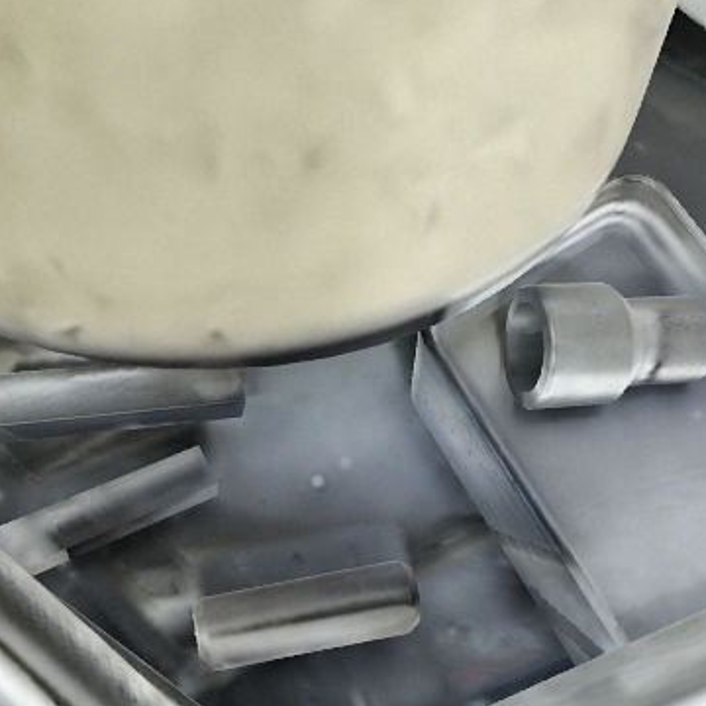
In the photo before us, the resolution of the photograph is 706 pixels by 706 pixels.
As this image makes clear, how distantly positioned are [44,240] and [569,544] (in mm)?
131

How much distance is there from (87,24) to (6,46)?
13 millimetres

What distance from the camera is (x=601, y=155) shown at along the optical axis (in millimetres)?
224

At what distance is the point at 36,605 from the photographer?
159 millimetres

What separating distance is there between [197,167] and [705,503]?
142mm

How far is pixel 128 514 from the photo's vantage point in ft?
0.697

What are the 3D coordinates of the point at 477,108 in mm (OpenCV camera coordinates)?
(20, -40, 173)

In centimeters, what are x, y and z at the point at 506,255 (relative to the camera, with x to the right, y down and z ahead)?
(3.2, -2.0, 21.7)

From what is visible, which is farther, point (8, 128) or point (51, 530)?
point (51, 530)

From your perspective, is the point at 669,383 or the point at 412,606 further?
the point at 669,383

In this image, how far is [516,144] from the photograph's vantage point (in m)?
0.187

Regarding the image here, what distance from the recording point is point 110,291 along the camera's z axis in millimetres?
180

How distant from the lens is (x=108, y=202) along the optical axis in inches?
6.41

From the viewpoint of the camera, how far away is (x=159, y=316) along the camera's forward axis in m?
0.186

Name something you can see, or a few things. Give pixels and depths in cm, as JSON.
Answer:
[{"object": "large socket", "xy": [616, 336], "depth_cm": 22.3}]

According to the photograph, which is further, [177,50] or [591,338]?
[591,338]

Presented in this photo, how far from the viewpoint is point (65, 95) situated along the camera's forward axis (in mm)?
149

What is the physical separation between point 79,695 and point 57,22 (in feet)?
0.334
